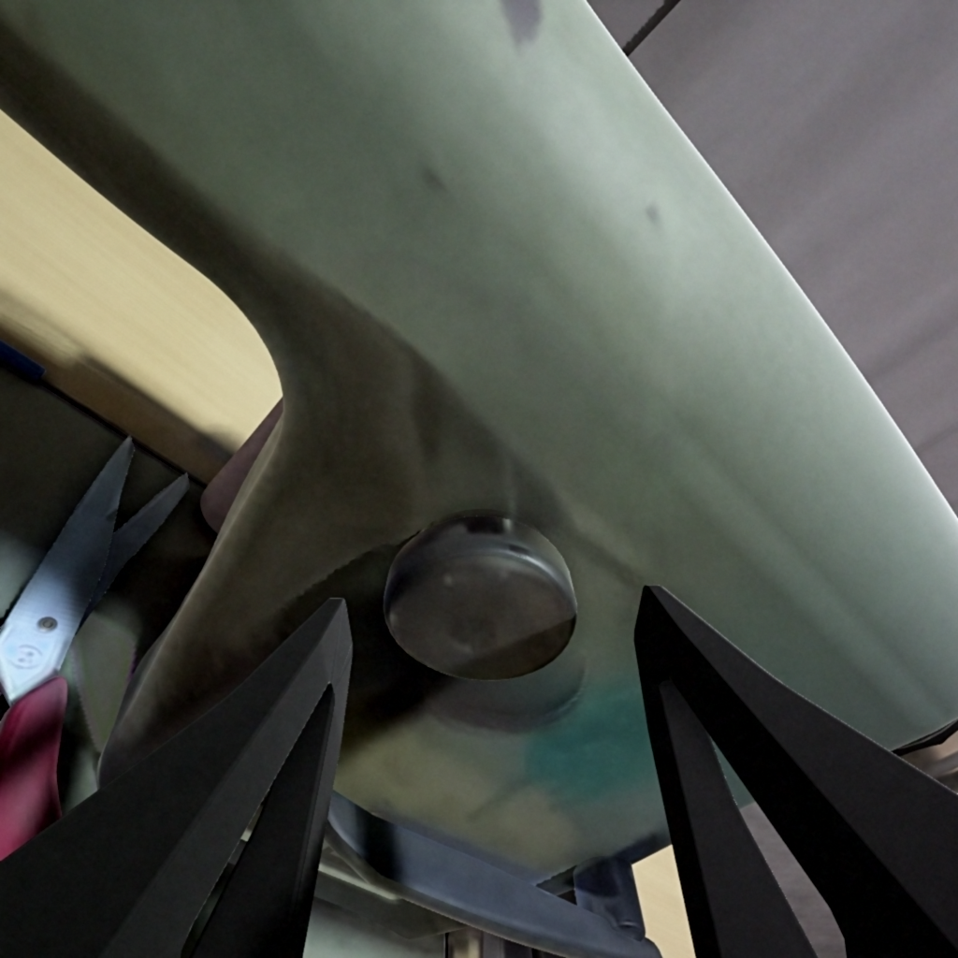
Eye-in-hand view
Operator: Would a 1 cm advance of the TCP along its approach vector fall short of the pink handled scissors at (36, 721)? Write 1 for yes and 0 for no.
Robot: 1
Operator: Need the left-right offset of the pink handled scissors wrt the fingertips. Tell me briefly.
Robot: Something like 12 cm to the left.
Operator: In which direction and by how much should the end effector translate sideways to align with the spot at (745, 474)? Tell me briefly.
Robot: 5 cm to the right.
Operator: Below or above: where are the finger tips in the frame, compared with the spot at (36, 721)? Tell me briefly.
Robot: The finger tips appear above the spot at (36, 721) in the frame.
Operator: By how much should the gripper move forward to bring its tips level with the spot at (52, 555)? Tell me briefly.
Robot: 7 cm ahead.
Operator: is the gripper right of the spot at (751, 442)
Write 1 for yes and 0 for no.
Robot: 0
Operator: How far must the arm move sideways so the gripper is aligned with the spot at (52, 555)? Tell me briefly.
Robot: That's 14 cm to the left.
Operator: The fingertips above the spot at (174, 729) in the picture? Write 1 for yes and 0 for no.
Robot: 1.
